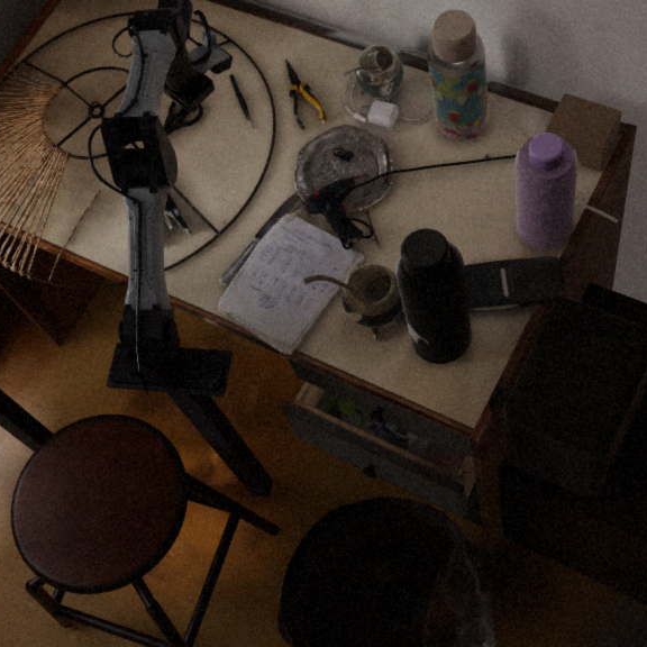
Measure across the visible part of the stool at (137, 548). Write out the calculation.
True span ≈ 46.7 cm
Opposite edges: (25, 464), (208, 602)
Span in pixels = √((208 - 25)² + (602 - 464)²) = 229 px
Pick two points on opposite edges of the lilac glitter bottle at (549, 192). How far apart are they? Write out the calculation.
True span ≈ 9.2 cm
Opposite edges: (515, 192), (574, 192)
Span in pixels = 574 - 515 = 59 px
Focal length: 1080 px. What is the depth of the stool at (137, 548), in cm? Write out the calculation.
Distance from the camera = focal length · true span / span in pixels = 1080 · 46.7 / 229 = 220.2 cm
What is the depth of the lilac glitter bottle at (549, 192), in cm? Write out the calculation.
Distance from the camera = focal length · true span / span in pixels = 1080 · 9.2 / 59 = 168.4 cm
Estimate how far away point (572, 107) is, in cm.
184.9
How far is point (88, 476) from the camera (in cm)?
210.2
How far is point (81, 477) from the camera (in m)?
2.103
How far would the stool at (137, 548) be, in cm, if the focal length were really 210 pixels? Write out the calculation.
Distance from the camera = focal length · true span / span in pixels = 210 · 46.7 / 229 = 42.8 cm
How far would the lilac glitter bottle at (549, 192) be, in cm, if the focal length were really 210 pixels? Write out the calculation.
Distance from the camera = focal length · true span / span in pixels = 210 · 9.2 / 59 = 32.7 cm
